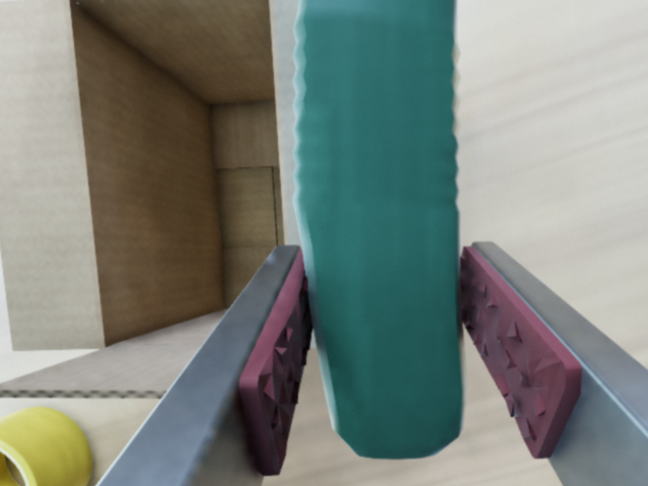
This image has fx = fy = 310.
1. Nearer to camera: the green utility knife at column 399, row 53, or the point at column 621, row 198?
the green utility knife at column 399, row 53
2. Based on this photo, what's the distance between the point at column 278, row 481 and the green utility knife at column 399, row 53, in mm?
310 millimetres
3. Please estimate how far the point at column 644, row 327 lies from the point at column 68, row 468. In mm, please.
463 millimetres
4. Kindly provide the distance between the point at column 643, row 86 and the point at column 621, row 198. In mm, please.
79 millimetres
